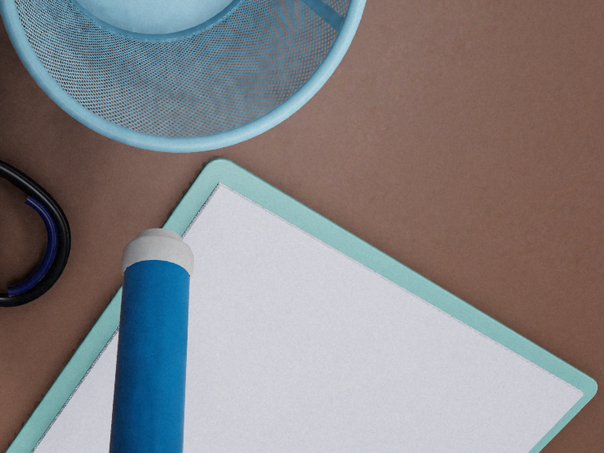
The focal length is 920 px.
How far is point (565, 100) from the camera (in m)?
0.367
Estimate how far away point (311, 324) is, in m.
0.395
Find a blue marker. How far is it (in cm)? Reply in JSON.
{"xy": [153, 369], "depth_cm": 17.7}
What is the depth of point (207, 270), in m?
0.377
